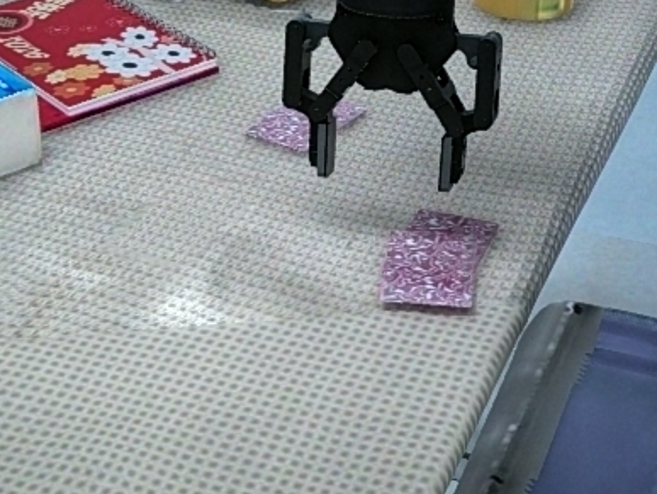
| camera-to-pink patterned card at x=428, y=270 distance | 41.9 inches |
| the spot at pixel x=274, y=392 / the red spiral calendar notebook at x=107, y=38 distance | 19.2 inches |
| camera range to the red spiral calendar notebook at x=107, y=38 | 53.2 inches |
| spatial distance the spot at pixel x=353, y=343 to the pink patterned card at x=428, y=270 | 3.5 inches |
| farther object (the spot at pixel x=357, y=104 | the spot at pixel x=438, y=389) | The spot at pixel x=357, y=104 |
